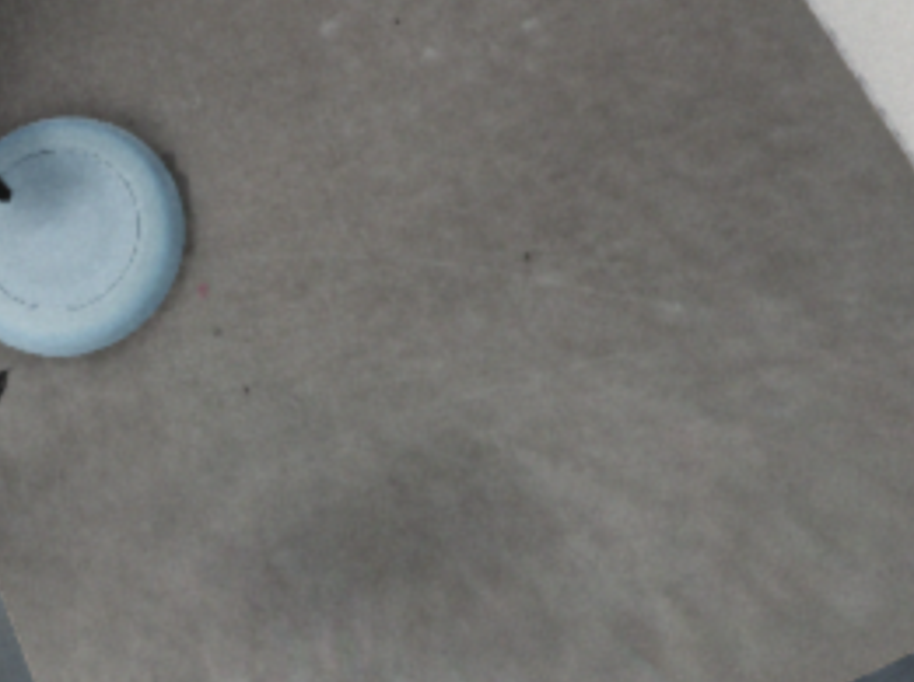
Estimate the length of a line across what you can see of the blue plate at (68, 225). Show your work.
Actual span ~ 19.0 cm
Edges: (64, 118), (64, 355)
Span in pixels = 355 - 118 = 237 px
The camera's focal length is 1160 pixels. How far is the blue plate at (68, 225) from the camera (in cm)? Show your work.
Distance from the camera = focal length * actual span / span in pixels = 1160 * 19.0 / 237 = 93.0 cm
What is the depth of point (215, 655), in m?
0.868
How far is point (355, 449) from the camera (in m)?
0.882
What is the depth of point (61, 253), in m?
0.912
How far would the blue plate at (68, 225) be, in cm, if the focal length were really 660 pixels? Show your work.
Distance from the camera = focal length * actual span / span in pixels = 660 * 19.0 / 237 = 52.9 cm
